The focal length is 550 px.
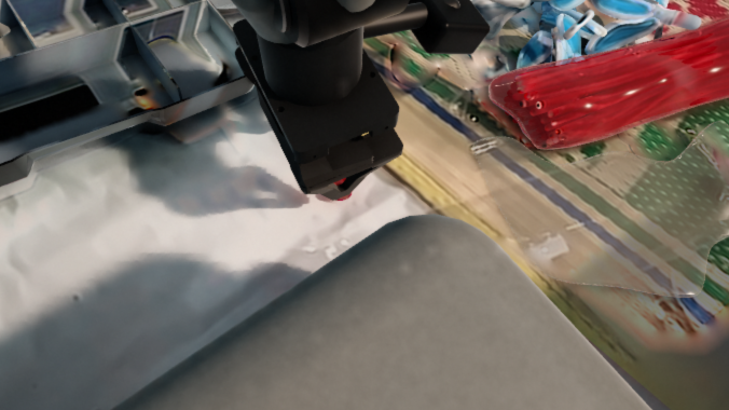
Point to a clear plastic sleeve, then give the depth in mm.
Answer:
(619, 208), 435 mm

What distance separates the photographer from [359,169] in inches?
12.85

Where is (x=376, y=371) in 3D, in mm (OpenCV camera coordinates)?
(4, 55, 183)

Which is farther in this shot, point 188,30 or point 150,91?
point 188,30

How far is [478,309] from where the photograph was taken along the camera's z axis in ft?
0.647

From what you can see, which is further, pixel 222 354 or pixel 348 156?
pixel 348 156

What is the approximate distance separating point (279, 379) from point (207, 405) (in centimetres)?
2.4

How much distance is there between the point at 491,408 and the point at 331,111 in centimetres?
18.3

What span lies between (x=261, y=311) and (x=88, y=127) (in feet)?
0.976

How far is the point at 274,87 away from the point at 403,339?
17.5 cm

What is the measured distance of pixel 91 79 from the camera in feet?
1.471

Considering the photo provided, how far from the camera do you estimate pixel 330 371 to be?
0.594 feet

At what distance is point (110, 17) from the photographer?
1.596 feet

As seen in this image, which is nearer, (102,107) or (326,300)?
(326,300)

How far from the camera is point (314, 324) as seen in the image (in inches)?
7.52

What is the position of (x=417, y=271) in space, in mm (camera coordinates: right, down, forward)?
(20, 24, 203)

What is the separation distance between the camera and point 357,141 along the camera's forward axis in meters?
0.326

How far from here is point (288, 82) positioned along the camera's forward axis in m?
0.293
